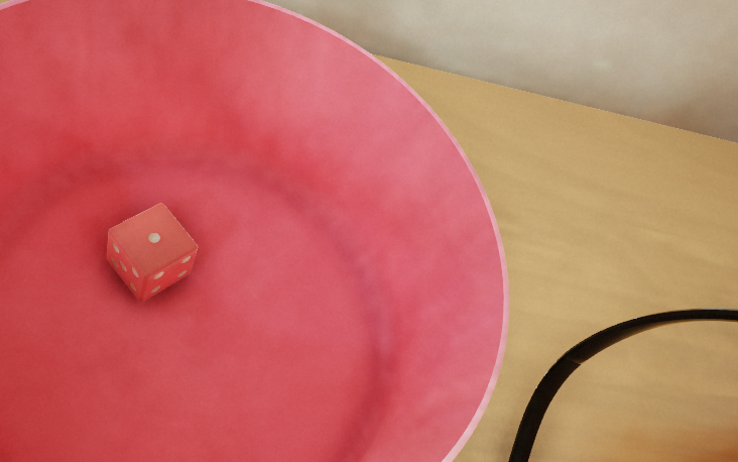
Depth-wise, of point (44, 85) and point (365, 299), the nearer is point (44, 85).
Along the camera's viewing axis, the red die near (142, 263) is 14.4 centimeters out.
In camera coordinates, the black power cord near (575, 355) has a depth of 14.8 centimeters.
